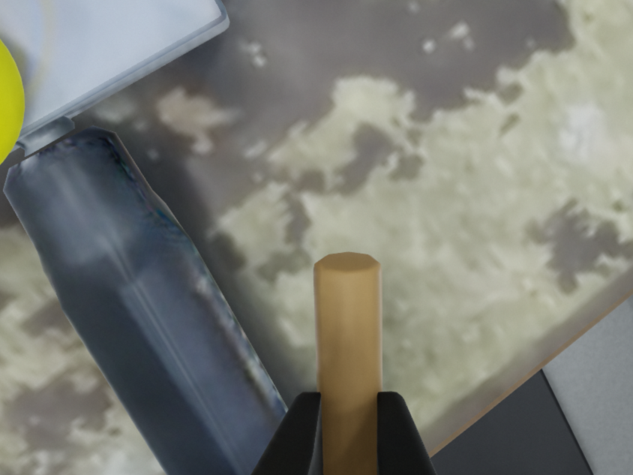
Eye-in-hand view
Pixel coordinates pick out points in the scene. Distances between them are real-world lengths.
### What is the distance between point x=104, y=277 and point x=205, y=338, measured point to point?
18 mm

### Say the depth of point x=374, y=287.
116 mm

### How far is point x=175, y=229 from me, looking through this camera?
143 mm

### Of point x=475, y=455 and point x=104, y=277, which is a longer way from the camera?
point x=475, y=455

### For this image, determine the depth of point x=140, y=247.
139 mm

